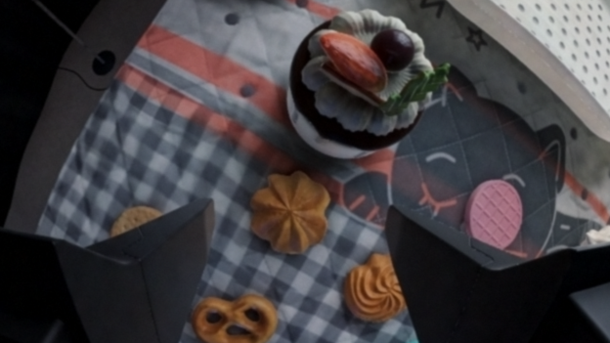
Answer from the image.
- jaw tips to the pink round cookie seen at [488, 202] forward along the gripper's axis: 6.0 cm
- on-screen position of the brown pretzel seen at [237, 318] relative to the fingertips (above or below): below
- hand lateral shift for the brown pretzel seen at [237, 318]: left by 2.9 cm
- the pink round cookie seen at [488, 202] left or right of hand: right
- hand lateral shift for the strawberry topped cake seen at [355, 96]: right by 2.2 cm
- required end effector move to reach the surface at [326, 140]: right by 1.3 cm, up by 1.5 cm, forward by 4.5 cm
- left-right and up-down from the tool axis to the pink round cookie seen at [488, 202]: right by 12.0 cm, down by 2.5 cm
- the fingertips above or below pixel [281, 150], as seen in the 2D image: below
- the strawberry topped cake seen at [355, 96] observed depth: 12.7 cm
